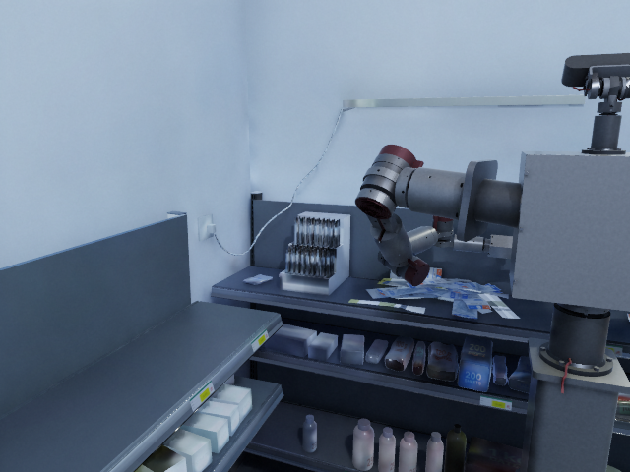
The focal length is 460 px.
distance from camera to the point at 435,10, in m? Depth: 1.6 meters.
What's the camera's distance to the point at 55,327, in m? It's about 1.0 meters away.
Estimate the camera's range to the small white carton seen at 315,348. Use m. About 1.6 meters.
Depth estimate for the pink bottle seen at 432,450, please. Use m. The pink bottle seen at 432,450 sits about 1.5 meters away.
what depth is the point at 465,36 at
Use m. Around 1.6 meters.
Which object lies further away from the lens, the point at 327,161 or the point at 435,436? The point at 327,161 is deeper.
